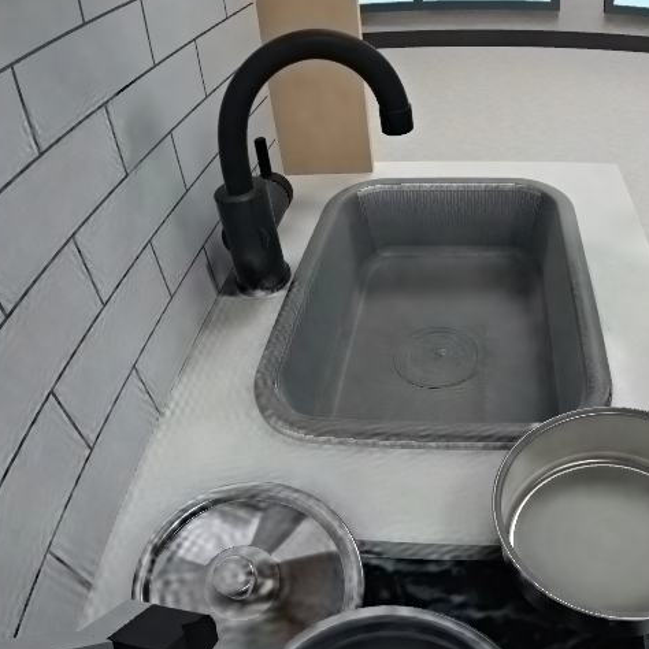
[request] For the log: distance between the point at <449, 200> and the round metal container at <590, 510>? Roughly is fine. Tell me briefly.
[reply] I get 28 cm.
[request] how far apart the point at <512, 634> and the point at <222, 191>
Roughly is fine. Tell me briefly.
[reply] About 27 cm, straight-line.
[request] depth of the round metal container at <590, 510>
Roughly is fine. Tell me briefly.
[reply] About 21 cm from the camera.
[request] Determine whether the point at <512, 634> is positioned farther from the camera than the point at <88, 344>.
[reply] no
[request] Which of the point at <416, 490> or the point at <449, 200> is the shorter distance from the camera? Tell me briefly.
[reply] The point at <416, 490> is closer.
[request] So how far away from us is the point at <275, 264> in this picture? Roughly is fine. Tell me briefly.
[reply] Close to 36 cm.
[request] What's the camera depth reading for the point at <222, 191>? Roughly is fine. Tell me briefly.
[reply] Approximately 33 cm.
